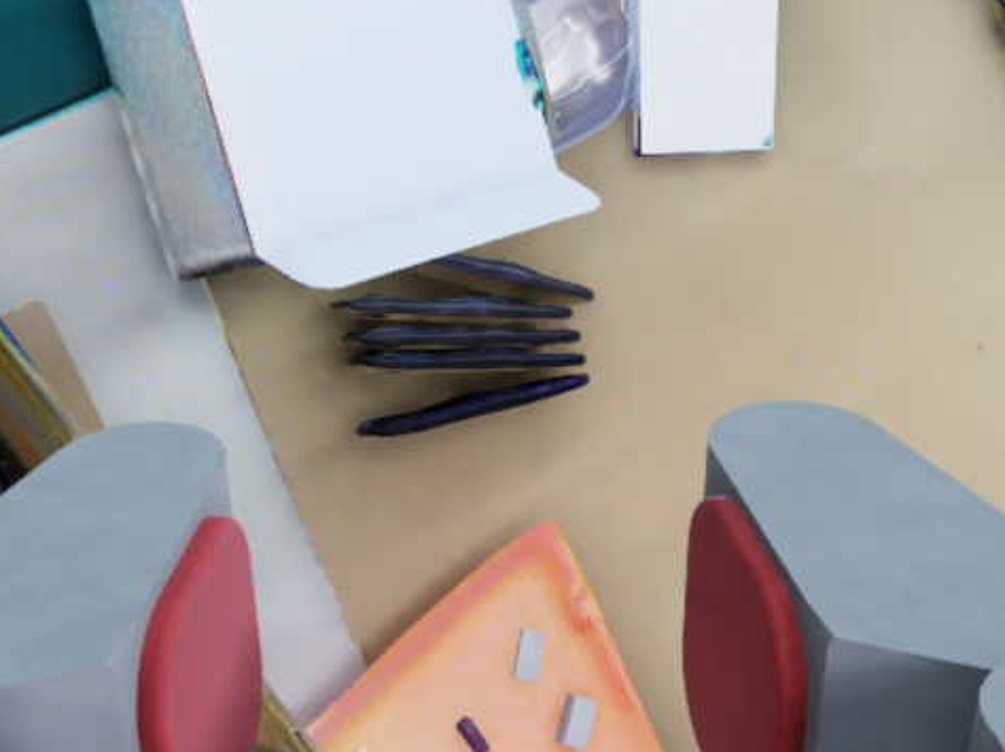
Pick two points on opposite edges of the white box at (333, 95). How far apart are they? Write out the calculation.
True size ≈ 14.8 cm
Edge pixels: (133, 157), (536, 33)
Size in the image = √((536 - 133)² + (157 - 33)²) = 422 px
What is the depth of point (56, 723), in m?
0.120
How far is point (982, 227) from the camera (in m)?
0.711
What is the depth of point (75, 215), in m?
0.453
